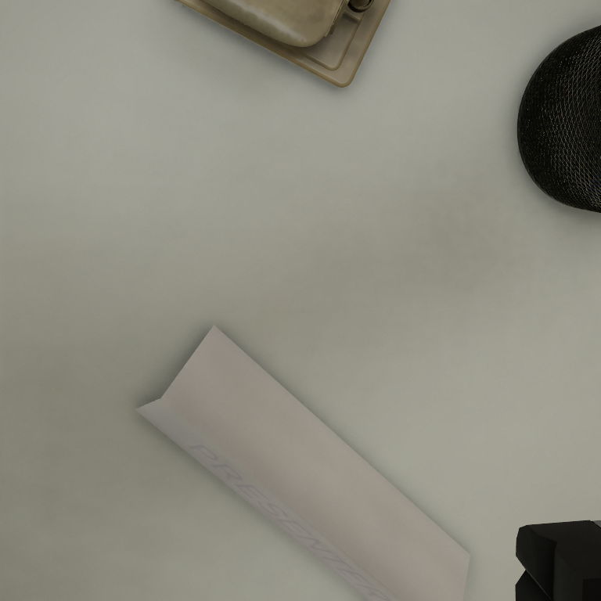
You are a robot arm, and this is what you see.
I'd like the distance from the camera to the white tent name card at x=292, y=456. 28.8 centimetres
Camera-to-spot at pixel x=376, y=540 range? 29.9 centimetres
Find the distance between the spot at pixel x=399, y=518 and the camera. 31.6 centimetres
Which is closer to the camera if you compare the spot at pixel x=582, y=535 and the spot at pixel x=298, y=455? The spot at pixel x=582, y=535
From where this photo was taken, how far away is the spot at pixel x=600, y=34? 23.7 centimetres
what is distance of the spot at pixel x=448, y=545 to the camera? 33.1 centimetres
